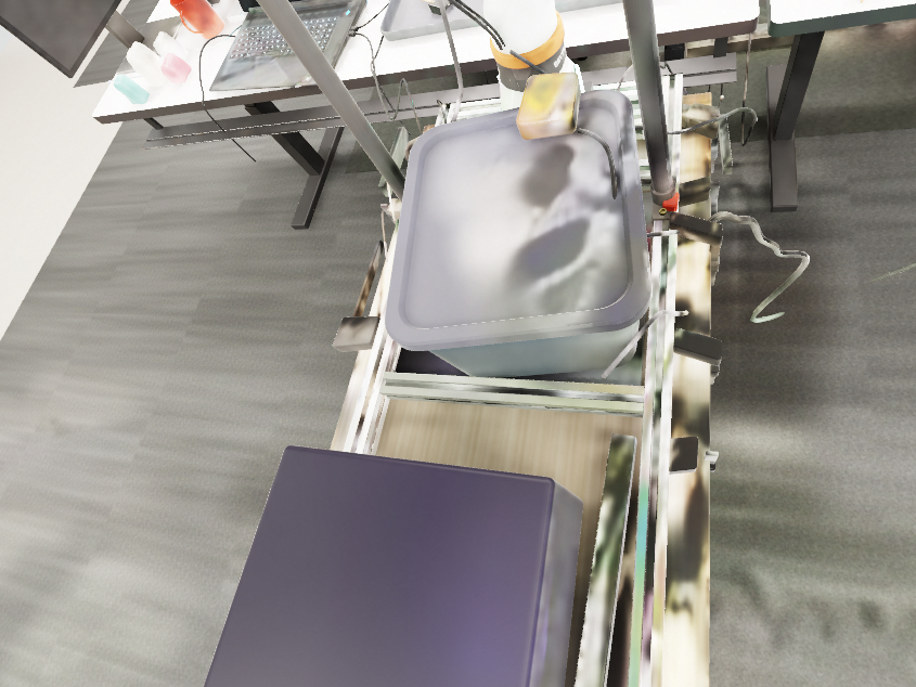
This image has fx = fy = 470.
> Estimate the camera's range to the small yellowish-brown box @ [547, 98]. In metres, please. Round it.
Looks like 0.66 meters.
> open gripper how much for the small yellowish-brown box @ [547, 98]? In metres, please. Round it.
I'd say 0.09 meters.
